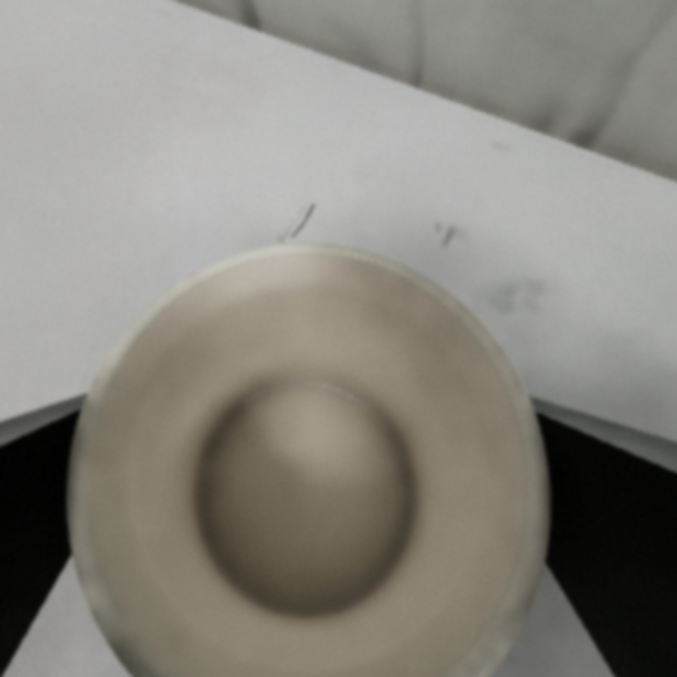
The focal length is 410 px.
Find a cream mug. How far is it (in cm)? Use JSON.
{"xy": [363, 585], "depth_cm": 11.0}
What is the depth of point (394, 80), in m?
0.26
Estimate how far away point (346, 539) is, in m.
0.12
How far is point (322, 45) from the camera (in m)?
0.27
